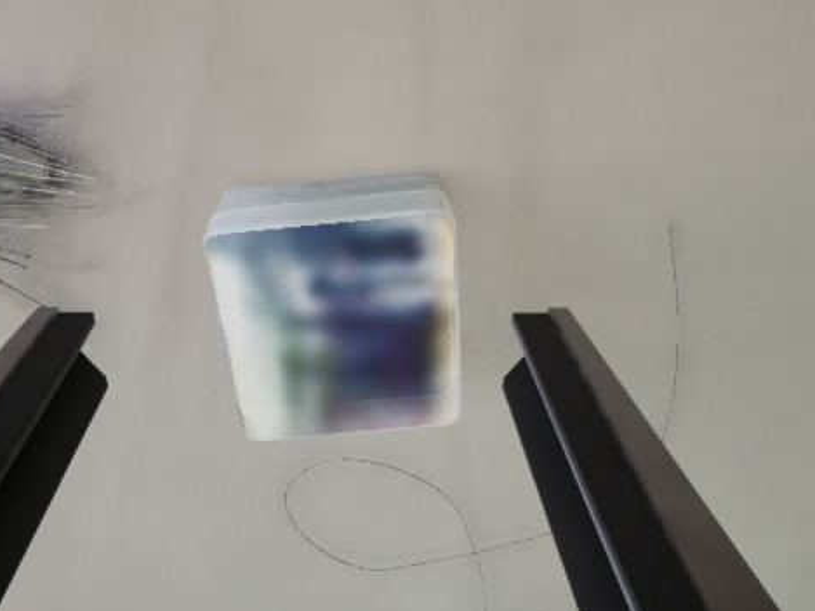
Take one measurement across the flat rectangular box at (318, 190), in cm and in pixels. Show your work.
True size ≈ 6.6 cm
Edge pixels: (224, 193), (448, 188)
Size in the image = √((448 − 224)² + (193 − 188)²) = 224 px
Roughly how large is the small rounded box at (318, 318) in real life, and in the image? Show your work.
True size ≈ 6.8 cm
Edge pixels: (219, 328), (458, 305)
Size in the image = √((458 − 219)² + (328 − 305)²) = 240 px
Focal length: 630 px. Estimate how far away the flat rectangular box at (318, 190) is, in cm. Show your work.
Depth = focal length × true size / size in the image = 630 × 6.6 / 224 = 18.6 cm
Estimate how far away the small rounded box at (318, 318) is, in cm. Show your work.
Depth = focal length × true size / size in the image = 630 × 6.8 / 240 = 17.9 cm
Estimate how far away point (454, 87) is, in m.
0.180
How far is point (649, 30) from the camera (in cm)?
17.3
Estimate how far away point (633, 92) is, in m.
0.181
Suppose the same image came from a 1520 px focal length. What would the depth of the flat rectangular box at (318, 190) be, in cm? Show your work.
Depth = focal length × true size / size in the image = 1520 × 6.6 / 224 = 44.8 cm
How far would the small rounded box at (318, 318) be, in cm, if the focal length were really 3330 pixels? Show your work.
Depth = focal length × true size / size in the image = 3330 × 6.8 / 240 = 94.3 cm
